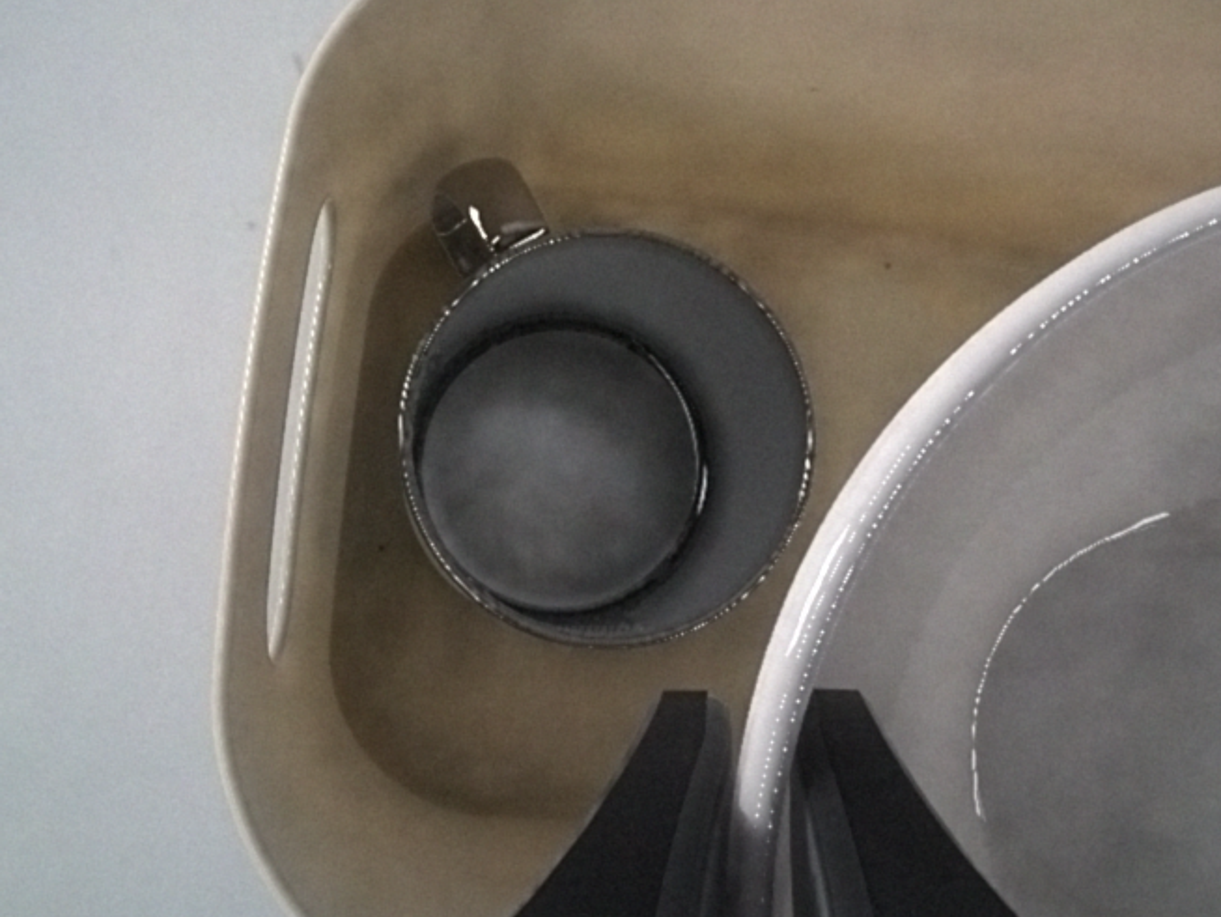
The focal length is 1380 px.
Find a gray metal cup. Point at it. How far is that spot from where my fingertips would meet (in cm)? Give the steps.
Where the fingertips would meet: pixel (760, 793), depth ≈ 11.8 cm
Gray metal cup: pixel (671, 495), depth ≈ 34.8 cm
Ahead = object depth − fingertip depth = 34.8 − 11.8 = 23.0 cm
Right of the fingertips ≈ -1.5 cm
Down from the fingertips ≈ 0.7 cm
Total distance = √(ahead² + right² + down²) = √(23.0² + (-1.5)² + 0.7²) = 23.1 cm
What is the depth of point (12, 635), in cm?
31.2
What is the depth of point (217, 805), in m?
0.31
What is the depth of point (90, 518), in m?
0.32
